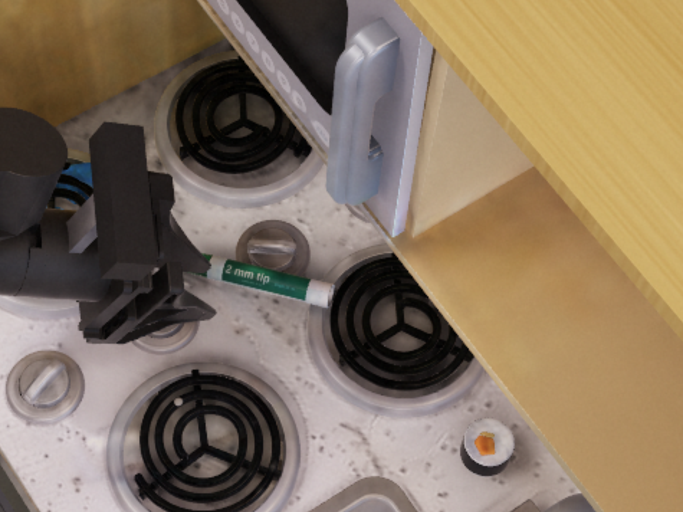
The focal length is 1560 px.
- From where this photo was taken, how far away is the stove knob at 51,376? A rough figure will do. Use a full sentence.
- From the lens, the stove knob at 51,376 is about 1.07 m away.
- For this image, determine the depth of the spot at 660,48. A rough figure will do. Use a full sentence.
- The spot at 660,48 sits 0.69 m from the camera.
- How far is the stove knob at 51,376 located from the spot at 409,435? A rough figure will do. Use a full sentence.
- Going straight from the stove knob at 51,376 to the spot at 409,435 covers 0.25 m.
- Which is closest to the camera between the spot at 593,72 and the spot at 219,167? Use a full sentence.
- Between the spot at 593,72 and the spot at 219,167, the one more in the foreground is the spot at 593,72.
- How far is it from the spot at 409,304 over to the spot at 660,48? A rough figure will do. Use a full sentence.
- The distance from the spot at 409,304 to the spot at 660,48 is 0.44 m.
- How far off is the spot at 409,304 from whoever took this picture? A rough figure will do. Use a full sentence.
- The scene depth at the spot at 409,304 is 1.11 m.
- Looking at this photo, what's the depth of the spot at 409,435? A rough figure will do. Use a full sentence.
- Measured from the camera, the spot at 409,435 is 1.08 m away.
